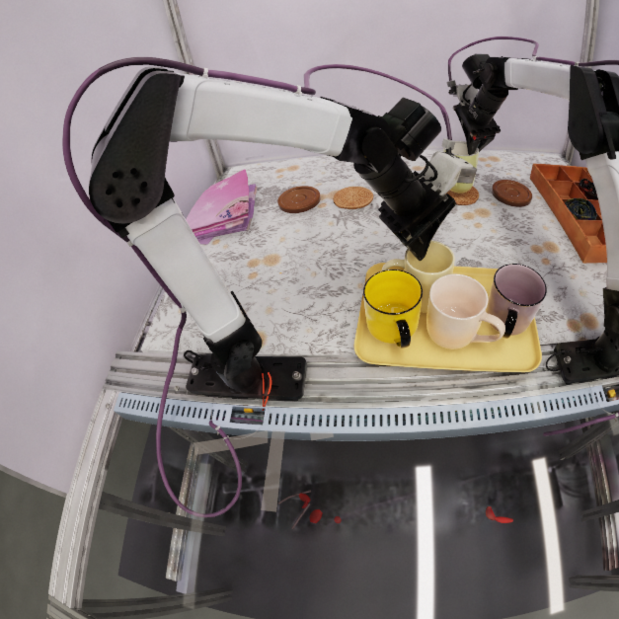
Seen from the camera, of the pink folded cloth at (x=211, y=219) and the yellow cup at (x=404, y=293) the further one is the pink folded cloth.
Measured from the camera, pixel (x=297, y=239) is 76 cm away.
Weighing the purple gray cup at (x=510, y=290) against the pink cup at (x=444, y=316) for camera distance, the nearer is the pink cup.
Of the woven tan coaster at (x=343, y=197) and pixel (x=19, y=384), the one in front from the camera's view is pixel (x=19, y=384).
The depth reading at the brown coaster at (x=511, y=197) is 72 cm.
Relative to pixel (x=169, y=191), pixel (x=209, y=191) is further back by 64 cm.
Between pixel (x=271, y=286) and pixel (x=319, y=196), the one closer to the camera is pixel (x=271, y=286).
